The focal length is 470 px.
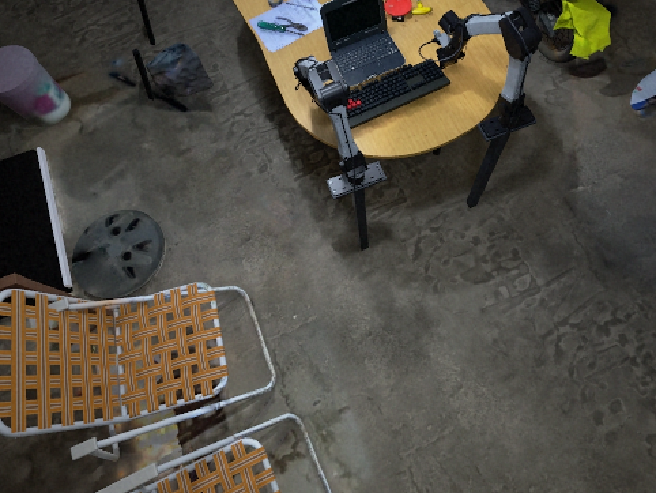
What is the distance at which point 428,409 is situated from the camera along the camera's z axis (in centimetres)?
215.3

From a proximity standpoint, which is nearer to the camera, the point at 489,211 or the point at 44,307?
the point at 44,307

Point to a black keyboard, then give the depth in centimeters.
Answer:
(383, 97), 176.9 centimeters

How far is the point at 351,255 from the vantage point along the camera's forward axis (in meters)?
2.43

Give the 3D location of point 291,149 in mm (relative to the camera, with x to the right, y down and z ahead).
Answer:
(-206, -560, 2671)

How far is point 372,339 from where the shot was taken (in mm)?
2280

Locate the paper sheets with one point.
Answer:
[312, 15]

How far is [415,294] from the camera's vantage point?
2326 millimetres

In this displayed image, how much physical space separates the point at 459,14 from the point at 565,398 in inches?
69.85

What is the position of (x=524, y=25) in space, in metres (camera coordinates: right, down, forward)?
(0.611, -0.688, 1.389)

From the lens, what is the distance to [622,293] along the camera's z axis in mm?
2216

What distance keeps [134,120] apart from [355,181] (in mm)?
1816

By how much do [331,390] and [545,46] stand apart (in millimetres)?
2277

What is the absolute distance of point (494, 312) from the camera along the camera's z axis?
2.26 m

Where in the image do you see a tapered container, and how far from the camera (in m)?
[10, 79], 2.562 m

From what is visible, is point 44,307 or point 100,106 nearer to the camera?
point 44,307

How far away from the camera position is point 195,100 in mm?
2853

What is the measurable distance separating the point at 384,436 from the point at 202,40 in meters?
2.58

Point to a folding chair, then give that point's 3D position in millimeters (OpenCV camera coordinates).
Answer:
[44,354], at (-985, 374, 1700)

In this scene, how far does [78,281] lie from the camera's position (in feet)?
8.23

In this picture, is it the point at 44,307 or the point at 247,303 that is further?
the point at 247,303
